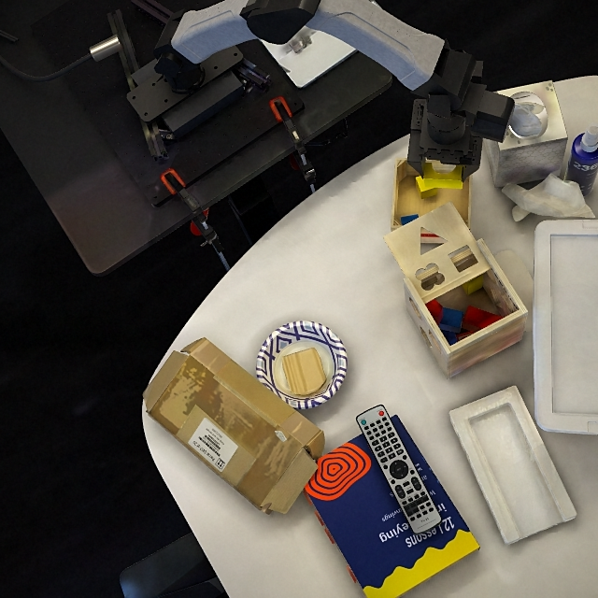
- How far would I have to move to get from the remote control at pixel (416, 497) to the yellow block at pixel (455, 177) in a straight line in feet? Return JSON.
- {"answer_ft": 1.6}
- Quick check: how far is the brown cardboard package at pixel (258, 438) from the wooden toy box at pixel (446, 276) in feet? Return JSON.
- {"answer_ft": 1.3}
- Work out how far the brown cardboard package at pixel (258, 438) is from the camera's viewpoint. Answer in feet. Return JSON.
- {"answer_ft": 5.1}
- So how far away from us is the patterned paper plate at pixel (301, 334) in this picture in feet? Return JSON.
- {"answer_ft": 5.4}
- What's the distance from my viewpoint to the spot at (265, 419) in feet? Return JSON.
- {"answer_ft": 5.1}
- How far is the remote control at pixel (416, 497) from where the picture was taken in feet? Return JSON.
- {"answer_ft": 4.9}
